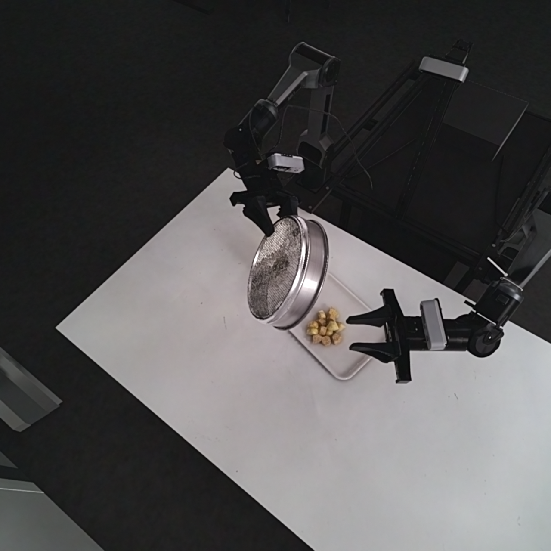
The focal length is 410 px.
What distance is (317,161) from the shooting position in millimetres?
1138

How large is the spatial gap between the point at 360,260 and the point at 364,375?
32.5 centimetres

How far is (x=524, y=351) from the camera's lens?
0.993 metres

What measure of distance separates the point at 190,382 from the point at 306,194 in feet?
2.098

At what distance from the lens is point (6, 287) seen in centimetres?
198.6

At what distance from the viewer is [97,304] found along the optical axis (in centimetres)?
108.2

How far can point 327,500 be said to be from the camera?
839mm

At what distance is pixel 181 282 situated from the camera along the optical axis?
1111 mm

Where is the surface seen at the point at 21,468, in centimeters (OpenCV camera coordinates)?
(-97.8, 74.4, 157.1)

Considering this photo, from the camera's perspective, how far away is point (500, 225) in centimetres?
118.4

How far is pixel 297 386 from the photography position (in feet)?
3.149

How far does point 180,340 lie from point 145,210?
1.378m

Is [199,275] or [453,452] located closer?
[453,452]

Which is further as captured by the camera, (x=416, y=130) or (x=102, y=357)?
(x=416, y=130)

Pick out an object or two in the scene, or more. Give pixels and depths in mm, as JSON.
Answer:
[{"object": "silver sieve", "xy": [315, 237], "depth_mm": 668}]

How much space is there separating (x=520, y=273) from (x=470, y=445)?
0.420m

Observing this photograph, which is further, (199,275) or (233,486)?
(233,486)

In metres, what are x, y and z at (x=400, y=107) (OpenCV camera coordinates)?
(0.445, -0.599, 1.458)
